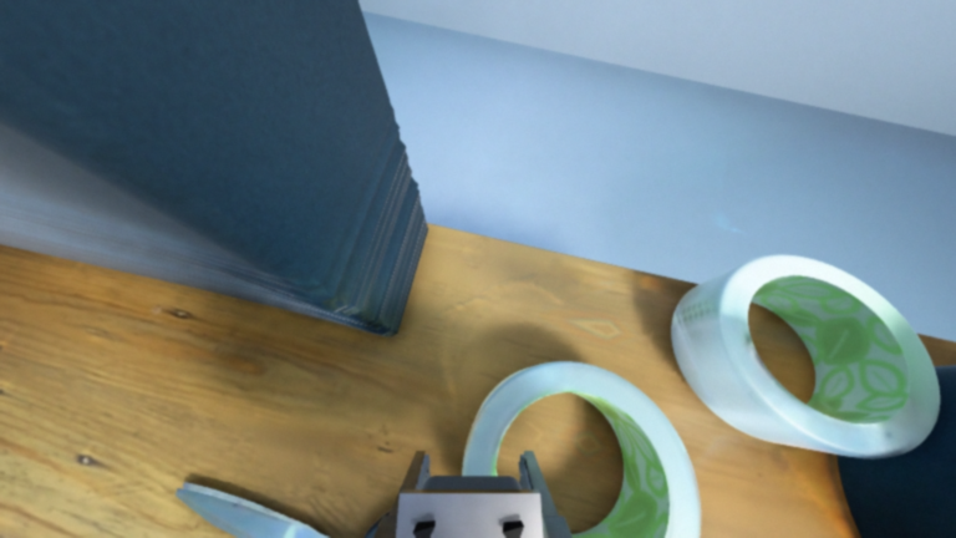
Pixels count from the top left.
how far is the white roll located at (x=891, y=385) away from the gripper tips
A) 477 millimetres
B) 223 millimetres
B
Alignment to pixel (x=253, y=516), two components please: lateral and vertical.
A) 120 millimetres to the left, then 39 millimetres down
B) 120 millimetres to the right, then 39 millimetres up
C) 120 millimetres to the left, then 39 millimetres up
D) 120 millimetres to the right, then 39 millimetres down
A
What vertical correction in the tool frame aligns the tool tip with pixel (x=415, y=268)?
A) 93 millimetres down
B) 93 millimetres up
B
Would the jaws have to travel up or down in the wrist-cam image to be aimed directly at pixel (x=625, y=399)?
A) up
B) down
A
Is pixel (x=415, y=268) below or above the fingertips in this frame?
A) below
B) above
B
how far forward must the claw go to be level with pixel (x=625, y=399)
6 millimetres.
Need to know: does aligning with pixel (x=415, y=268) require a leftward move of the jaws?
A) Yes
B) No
A
